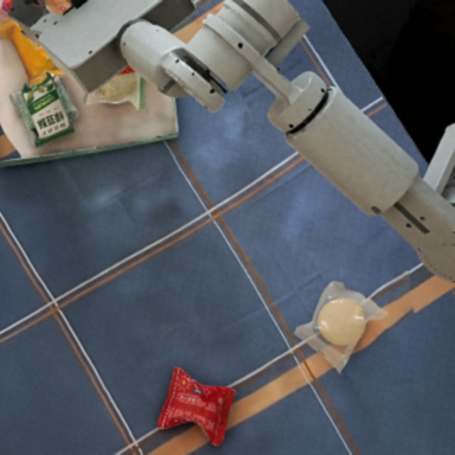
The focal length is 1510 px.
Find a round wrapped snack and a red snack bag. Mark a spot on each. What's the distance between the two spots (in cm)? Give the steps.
Round wrapped snack: at (350, 309), depth: about 185.6 cm
Red snack bag: at (212, 412), depth: about 183.3 cm
Difference across the image: about 21.0 cm
Depth difference = 185.6 - 183.3 = 2.3 cm
Straight-line distance = sqrt(difference across the image^2 + depth difference^2) = sqrt(21.0^2 + 2.3^2) = 21.1 cm
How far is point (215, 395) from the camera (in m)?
1.845
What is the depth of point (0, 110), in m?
1.939
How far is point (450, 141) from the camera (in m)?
1.599
